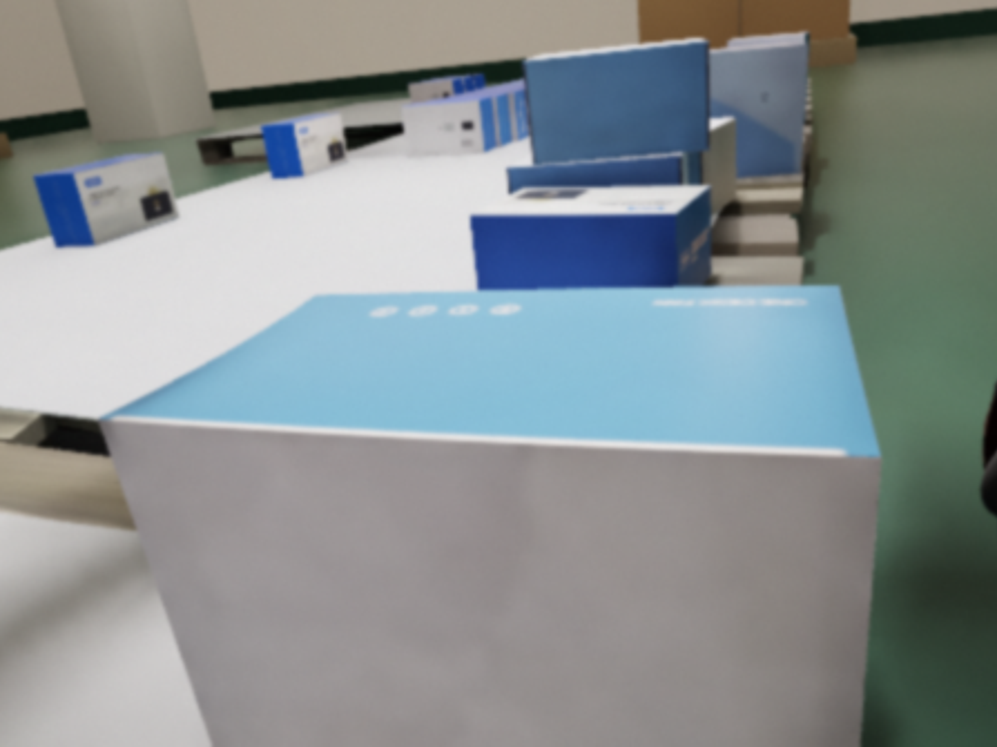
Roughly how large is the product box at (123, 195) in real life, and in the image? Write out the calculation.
Actual size ≈ 17.4 cm
Opposite edges: (44, 215), (171, 184)
Size in pixels = √((171 - 44)² + (215 - 184)²) = 131 px
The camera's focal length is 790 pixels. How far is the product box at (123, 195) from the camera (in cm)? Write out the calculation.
Distance from the camera = focal length × actual size / size in pixels = 790 × 17.4 / 131 = 104.9 cm
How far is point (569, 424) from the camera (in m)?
0.146
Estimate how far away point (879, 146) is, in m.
1.641
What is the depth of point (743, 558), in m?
0.137
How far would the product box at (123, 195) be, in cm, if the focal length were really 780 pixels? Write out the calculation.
Distance from the camera = focal length × actual size / size in pixels = 780 × 17.4 / 131 = 103.6 cm
